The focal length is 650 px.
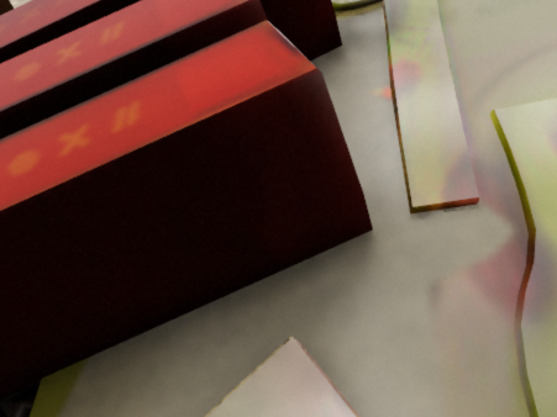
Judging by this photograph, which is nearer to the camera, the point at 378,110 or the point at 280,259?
the point at 280,259

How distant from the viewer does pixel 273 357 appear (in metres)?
0.146

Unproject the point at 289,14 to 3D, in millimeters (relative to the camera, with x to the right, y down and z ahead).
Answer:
(4, -66, 223)

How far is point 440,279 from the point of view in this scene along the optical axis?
0.153m

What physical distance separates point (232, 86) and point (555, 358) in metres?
0.087

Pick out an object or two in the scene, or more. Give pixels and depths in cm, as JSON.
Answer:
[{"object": "long red box", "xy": [200, 142], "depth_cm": 14.0}]

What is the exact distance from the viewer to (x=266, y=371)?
144mm

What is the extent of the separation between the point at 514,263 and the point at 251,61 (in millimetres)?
76

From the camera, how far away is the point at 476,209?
16.4cm

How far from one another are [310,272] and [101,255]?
2.05 inches

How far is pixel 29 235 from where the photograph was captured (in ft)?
0.471

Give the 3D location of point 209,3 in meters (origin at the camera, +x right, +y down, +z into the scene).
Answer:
(-0.018, -0.055, 0.174)

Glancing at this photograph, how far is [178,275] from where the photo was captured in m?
0.163

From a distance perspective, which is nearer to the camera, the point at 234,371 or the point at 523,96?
the point at 234,371

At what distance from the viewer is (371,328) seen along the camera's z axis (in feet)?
0.494

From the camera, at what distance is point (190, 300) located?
0.557 ft
